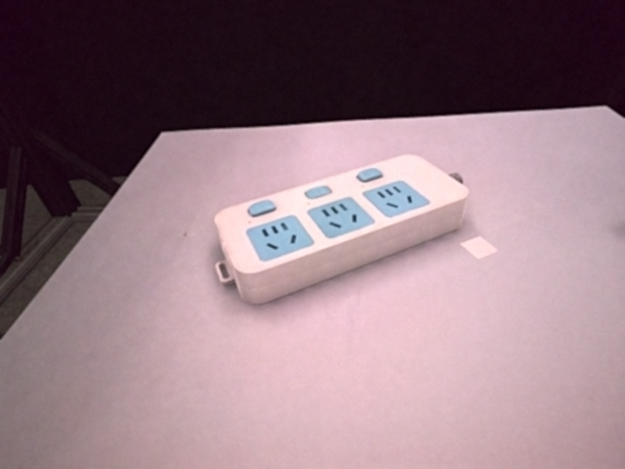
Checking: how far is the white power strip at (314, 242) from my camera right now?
22.0 centimetres.
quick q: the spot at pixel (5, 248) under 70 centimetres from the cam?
No.
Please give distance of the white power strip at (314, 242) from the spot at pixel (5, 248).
141.9 centimetres.
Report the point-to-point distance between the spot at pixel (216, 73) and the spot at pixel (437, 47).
74.3 centimetres.
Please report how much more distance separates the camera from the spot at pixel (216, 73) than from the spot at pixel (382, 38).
17.6 centimetres.
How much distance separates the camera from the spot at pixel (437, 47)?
116.1 centimetres.
